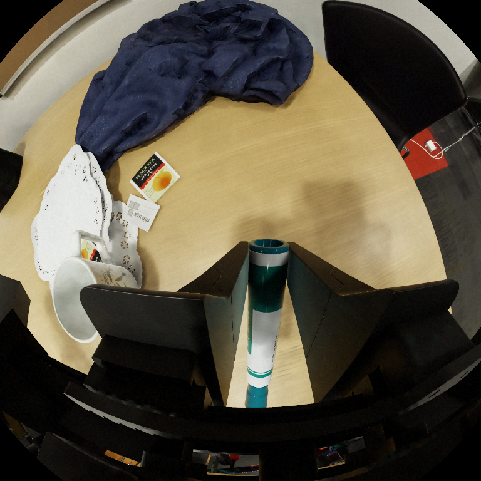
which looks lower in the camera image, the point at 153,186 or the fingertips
the fingertips

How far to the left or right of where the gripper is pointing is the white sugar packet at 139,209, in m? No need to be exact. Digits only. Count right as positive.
-0.15

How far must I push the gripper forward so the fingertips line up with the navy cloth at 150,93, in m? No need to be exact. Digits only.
0.22

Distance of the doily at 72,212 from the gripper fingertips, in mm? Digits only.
345

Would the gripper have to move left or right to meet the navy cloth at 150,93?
left

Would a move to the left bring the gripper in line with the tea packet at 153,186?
yes

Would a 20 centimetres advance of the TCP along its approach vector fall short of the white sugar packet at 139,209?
no

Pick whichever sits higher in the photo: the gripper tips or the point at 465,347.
the gripper tips

